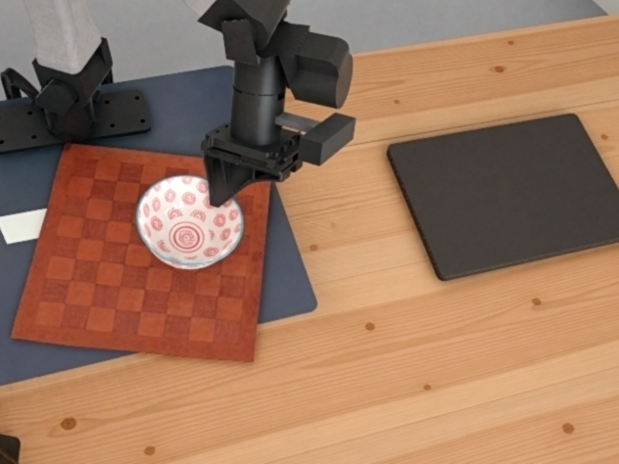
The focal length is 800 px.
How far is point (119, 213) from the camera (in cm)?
100.4
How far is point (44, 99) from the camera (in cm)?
96.5
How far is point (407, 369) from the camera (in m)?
0.96
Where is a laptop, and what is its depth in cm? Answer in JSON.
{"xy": [519, 185], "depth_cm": 110.1}
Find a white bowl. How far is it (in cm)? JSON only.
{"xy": [197, 241], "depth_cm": 94.3}
